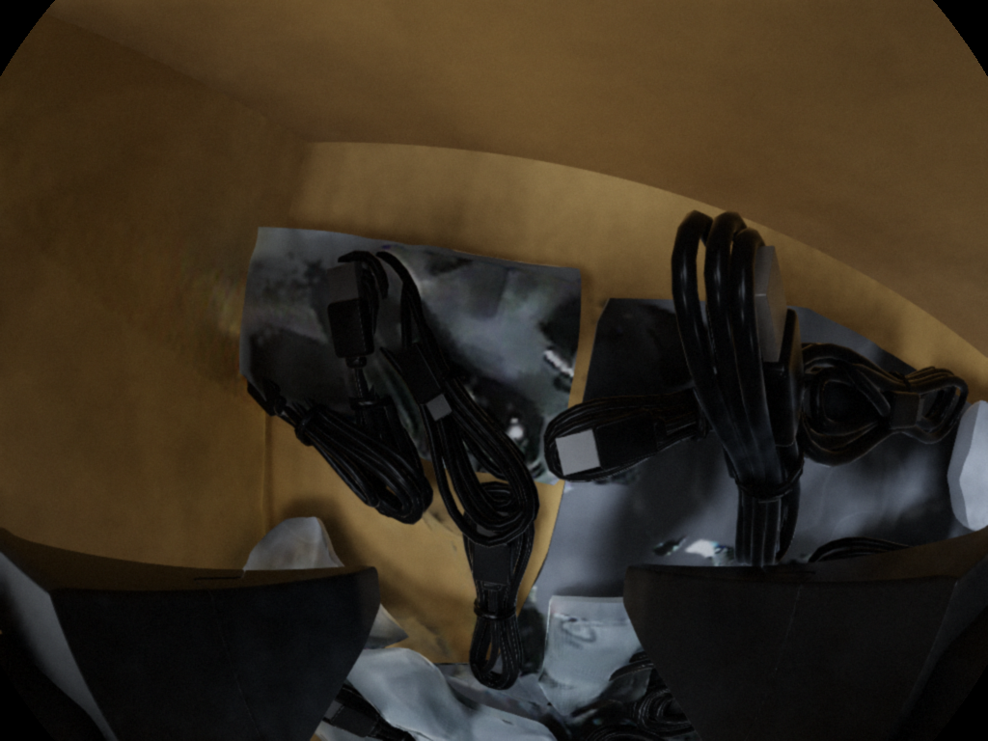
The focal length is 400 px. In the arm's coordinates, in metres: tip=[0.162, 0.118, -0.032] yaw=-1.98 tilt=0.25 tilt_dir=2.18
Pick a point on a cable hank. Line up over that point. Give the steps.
Cable hank: at (461, 417)
Going straight down, the gripper lands at: (516, 509)
Offset right in the picture ≈ -0.018 m
Offset up in the picture ≈ 0.028 m
Picture right, in the arm's axes = (cos(yaw), sin(yaw)) = (cos(-1.98), sin(-1.98)) = (-0.398, -0.917)
Picture up, in the arm's axes = (-sin(yaw), cos(yaw)) = (0.917, -0.398)
Move = offset right * picture right + offset up * picture up = -0.018 * (-0.398, -0.917) + 0.028 * (0.917, -0.398) = (0.033, 0.005) m
Goal = tip + move = (0.162, 0.118) + (0.033, 0.005) = (0.195, 0.123) m
Length of the move = sqrt(0.033^2 + 0.005^2) = 0.033 m
Lined up already (within 0.02 m)? 0.033 >= 0.02, so no
